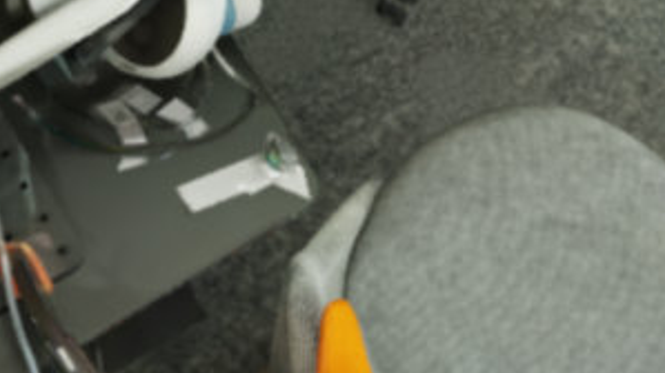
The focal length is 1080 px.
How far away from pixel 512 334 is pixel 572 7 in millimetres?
838

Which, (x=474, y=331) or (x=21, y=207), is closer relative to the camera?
(x=21, y=207)

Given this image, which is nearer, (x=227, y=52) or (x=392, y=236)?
(x=227, y=52)

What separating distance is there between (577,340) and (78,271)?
537 mm

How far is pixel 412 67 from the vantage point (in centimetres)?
165.4

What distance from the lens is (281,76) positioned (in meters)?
1.61

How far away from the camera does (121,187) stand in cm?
71.5

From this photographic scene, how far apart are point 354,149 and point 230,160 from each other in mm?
871

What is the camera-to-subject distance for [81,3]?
21.50 inches

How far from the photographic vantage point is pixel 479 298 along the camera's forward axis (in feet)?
3.44

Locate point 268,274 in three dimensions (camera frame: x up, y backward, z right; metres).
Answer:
(-0.123, -1.518, -0.090)

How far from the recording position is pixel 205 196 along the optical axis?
2.371ft

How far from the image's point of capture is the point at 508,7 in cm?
171.5

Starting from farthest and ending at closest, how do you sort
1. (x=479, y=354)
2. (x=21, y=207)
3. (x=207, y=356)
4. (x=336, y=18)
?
1. (x=336, y=18)
2. (x=207, y=356)
3. (x=479, y=354)
4. (x=21, y=207)

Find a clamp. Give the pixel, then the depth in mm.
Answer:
(61, 351), 633 mm

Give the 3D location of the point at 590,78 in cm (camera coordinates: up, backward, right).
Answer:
(16.7, -170.2, 39.7)

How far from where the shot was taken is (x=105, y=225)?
70.6 cm
